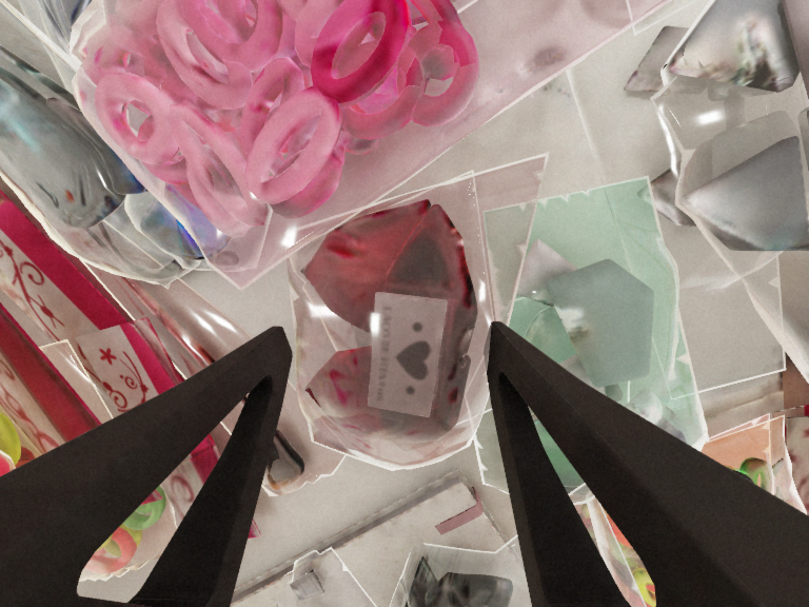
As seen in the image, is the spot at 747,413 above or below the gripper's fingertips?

Below.

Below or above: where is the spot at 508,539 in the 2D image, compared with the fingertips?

Below.

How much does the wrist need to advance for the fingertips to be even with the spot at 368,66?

About 2.2 cm.

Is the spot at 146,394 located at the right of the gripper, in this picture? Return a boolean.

False

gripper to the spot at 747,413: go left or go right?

Right.

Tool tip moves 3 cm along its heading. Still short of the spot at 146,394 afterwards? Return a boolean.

False

